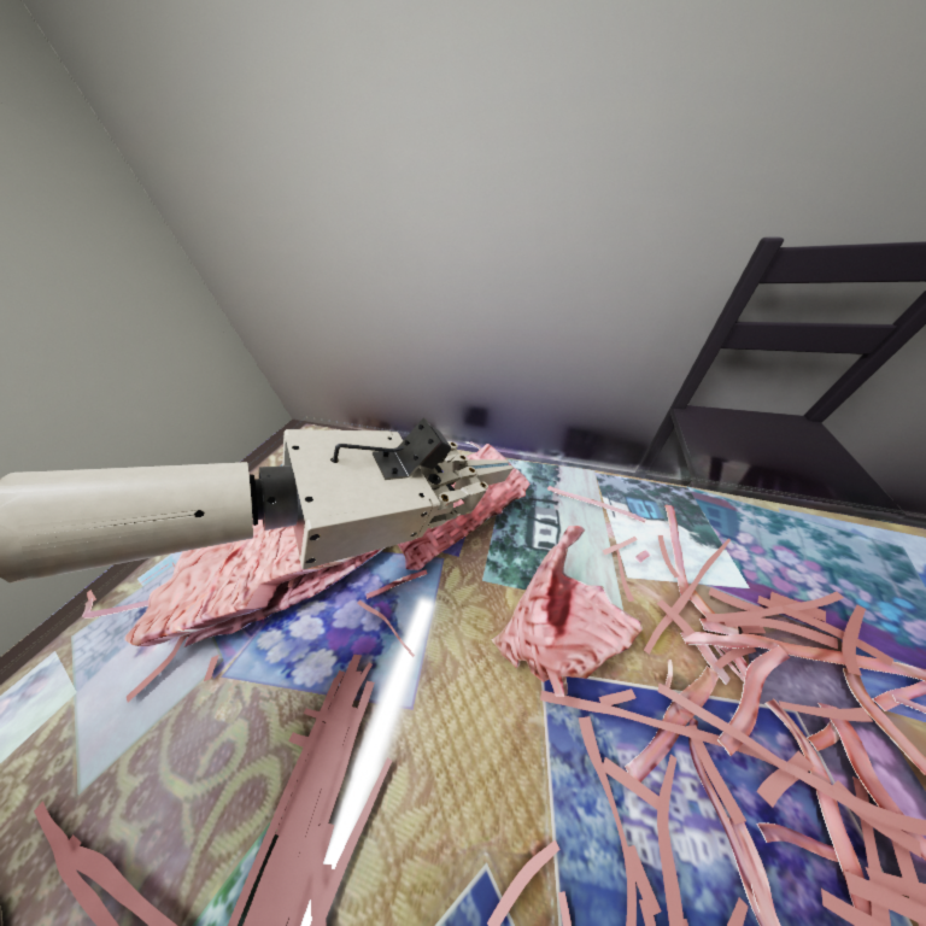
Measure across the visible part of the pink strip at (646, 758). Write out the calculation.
Actual span ≈ 4.1 cm
Endpoints: (631, 775), (671, 732)
Span in the image = √((671 - 631)² + (775 - 732)²) = 59 px
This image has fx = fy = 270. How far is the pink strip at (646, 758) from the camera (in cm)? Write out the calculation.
Depth = focal length · actual span / span in the image = 270 · 4.1 / 59 = 18.8 cm
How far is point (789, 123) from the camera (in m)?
0.579
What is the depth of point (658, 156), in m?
0.660
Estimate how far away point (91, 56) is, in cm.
86.7
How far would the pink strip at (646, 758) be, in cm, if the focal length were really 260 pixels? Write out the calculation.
Depth = focal length · actual span / span in the image = 260 · 4.1 / 59 = 18.1 cm
